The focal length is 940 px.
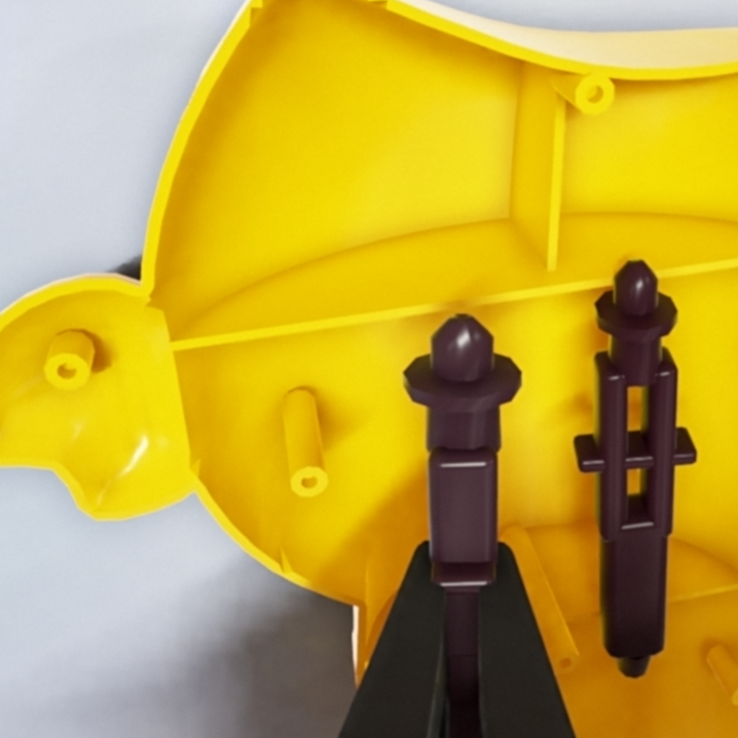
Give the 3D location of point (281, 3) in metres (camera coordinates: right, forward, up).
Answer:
(-0.009, 0.094, 0.037)

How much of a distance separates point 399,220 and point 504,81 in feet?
0.08

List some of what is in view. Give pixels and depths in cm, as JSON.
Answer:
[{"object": "brown plastic pin", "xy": [631, 627], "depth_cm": 13.2}]

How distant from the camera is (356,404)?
13.4cm

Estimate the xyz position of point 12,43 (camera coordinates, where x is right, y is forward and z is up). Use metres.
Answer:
(-0.040, 0.110, 0.037)

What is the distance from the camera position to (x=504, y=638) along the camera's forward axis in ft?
0.29

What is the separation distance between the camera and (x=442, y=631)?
91 mm

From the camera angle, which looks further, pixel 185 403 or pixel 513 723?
pixel 185 403

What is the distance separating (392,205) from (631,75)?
0.130 ft

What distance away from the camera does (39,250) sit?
123mm

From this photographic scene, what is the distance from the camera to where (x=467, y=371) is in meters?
0.09

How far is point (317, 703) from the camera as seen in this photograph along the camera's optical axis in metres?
0.17

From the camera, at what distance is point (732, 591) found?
14.7 cm

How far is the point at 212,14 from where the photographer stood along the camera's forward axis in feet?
0.37

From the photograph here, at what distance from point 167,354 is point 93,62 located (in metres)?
0.04

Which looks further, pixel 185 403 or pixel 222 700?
pixel 222 700

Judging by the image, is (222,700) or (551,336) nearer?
(551,336)
